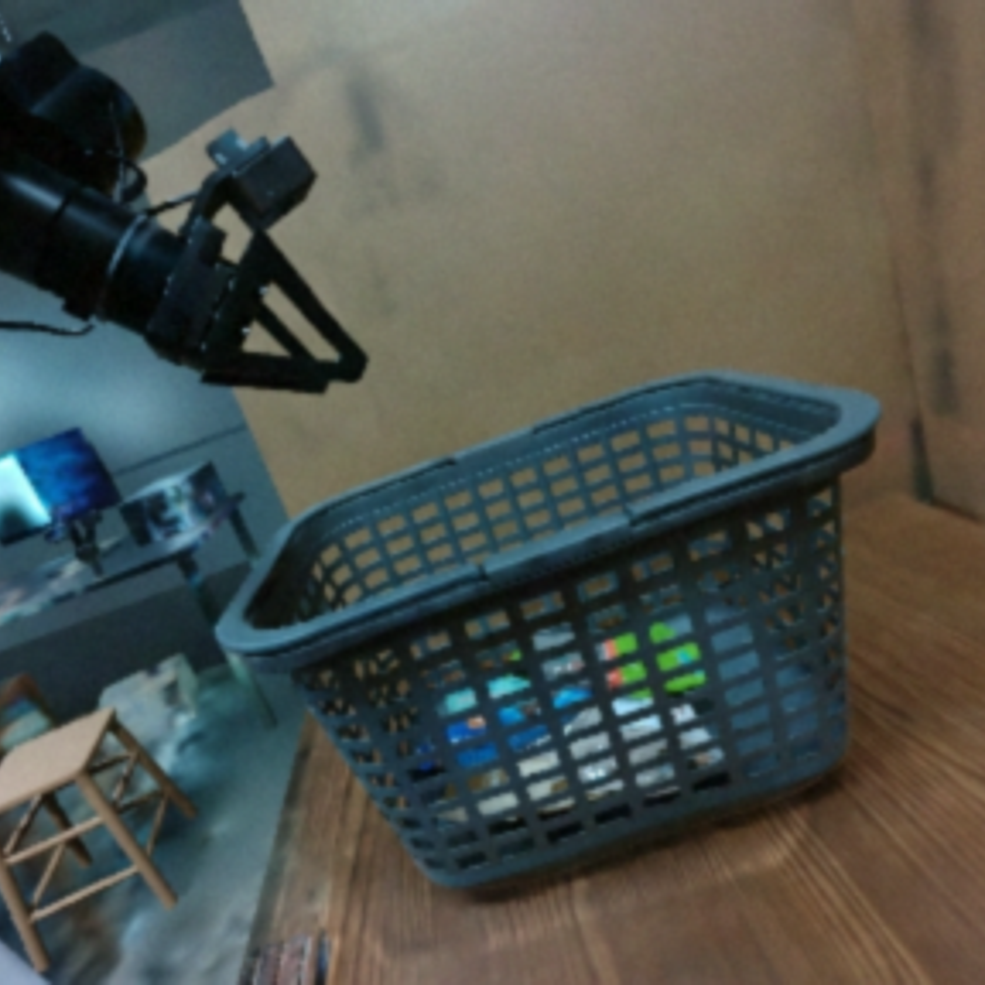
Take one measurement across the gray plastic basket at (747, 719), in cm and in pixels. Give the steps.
True span: about 36.3 cm
Edge pixels: (517, 431), (655, 837)
Apparent span = sqrt((655 - 517)^2 + (837 - 431)^2) = 429 px
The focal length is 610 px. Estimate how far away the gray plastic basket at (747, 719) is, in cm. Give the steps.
Depth = focal length * true span / apparent span = 610 * 36.3 / 429 = 51.6 cm
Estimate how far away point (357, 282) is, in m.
0.688
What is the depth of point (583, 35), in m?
0.625
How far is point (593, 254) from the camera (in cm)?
68.2
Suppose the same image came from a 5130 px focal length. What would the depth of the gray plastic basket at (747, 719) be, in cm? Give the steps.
Depth = focal length * true span / apparent span = 5130 * 36.3 / 429 = 434.1 cm
